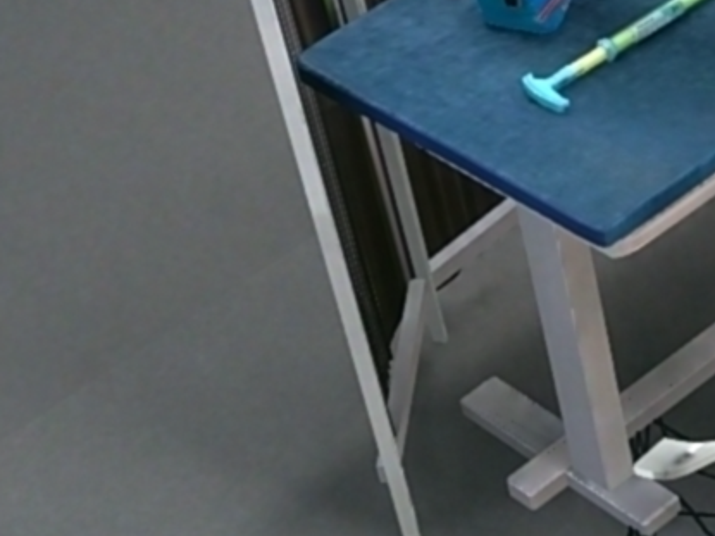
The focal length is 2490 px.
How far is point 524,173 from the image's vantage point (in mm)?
2953

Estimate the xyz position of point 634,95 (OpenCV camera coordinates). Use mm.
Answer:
(339, -211, 3027)

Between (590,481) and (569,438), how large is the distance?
72 mm

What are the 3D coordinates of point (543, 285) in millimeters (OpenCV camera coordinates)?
(248, 23, 3304)

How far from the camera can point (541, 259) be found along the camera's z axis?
3.268m

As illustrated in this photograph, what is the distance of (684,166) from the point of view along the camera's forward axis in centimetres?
289.8

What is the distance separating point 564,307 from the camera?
329.1 cm

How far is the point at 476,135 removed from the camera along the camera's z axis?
303.3 centimetres

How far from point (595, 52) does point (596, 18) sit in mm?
112

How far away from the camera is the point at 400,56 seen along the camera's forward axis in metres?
3.201

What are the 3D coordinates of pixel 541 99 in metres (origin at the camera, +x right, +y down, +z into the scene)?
(0.226, -0.207, 3.037)

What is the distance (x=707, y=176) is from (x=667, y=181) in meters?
0.061

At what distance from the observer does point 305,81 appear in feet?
10.638

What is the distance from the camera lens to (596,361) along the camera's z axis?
10.995ft

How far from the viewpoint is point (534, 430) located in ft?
11.882
